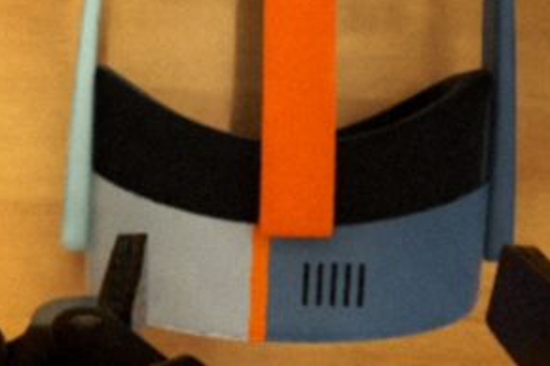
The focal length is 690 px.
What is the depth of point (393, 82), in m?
0.325
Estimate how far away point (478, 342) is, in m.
0.343
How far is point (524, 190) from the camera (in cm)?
33.1
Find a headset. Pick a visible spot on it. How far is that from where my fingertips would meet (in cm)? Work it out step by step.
Where the fingertips would meet: at (311, 257), depth: about 17.0 cm
Headset: at (321, 211), depth: about 23.6 cm
Forward = object depth - fingertip depth = 23.6 - 17.0 = 6.6 cm
Right of the fingertips: about 1.6 cm
Down from the fingertips: about -1.3 cm
Distance = sqrt(forward^2 + right^2 + down^2) = sqrt(6.6^2 + 1.6^2 + (-1.3)^2) = 6.9 cm
